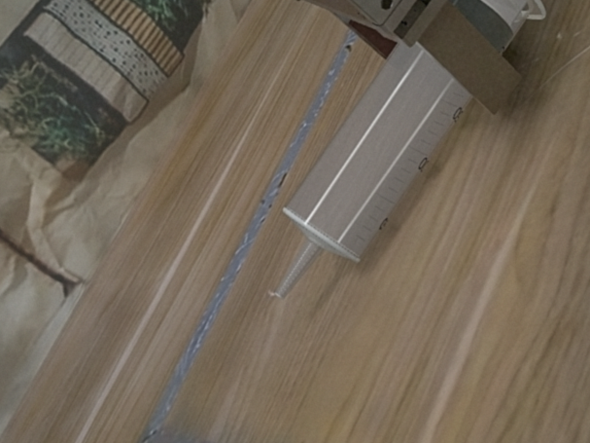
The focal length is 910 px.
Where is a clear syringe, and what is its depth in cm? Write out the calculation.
Position in the image: (387, 126)
Opposite edges: (321, 152), (397, 205)
Apparent size = sqrt((397 - 321)^2 + (205 - 152)^2) = 93 px
True size: about 4.6 cm
Distance from the camera = focal length * true size / apparent size = 910 * 4.6 / 93 = 45.0 cm
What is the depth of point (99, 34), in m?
0.811
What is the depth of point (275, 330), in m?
0.500
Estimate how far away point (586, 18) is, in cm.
43.9
